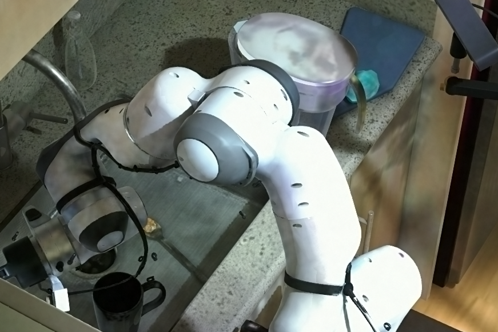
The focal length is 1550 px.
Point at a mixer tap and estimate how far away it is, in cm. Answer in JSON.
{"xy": [28, 116], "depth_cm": 285.2}
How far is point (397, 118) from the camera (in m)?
3.152
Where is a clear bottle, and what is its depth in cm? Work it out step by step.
Position in the image: (87, 71)
Edges: (65, 63), (95, 59)
Span in the image = sqrt((95 - 65)^2 + (63 - 59)^2) = 30 px
True span ≈ 5.8 cm
Distance from the camera = focal length * true span / span in the image = 1550 * 5.8 / 30 = 299.7 cm
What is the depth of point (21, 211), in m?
2.854
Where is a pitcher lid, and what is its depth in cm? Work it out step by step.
Position in the image: (314, 52)
Edges: (235, 24), (355, 68)
Span in the image = sqrt((355 - 235)^2 + (68 - 24)^2) = 128 px
True span ≈ 23.3 cm
Distance from the camera = focal length * true span / span in the image = 1550 * 23.3 / 128 = 282.1 cm
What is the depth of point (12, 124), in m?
2.828
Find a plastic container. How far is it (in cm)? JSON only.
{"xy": [319, 95], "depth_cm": 270.1}
